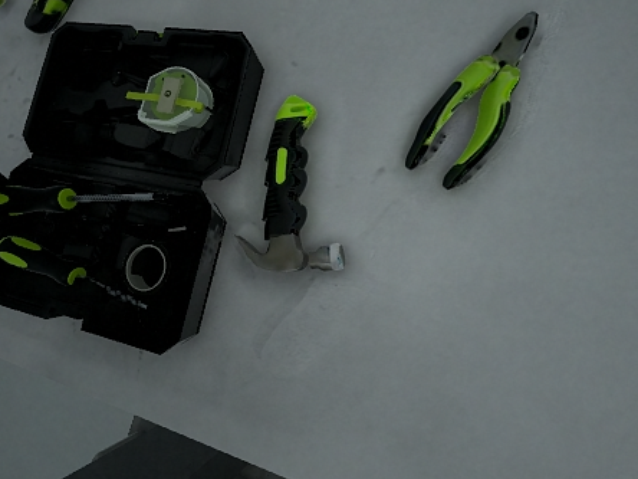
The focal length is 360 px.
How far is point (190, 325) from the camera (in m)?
0.33
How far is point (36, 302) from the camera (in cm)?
35.8
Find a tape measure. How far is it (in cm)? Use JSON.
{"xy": [171, 92], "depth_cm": 34.6}
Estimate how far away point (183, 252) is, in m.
0.36
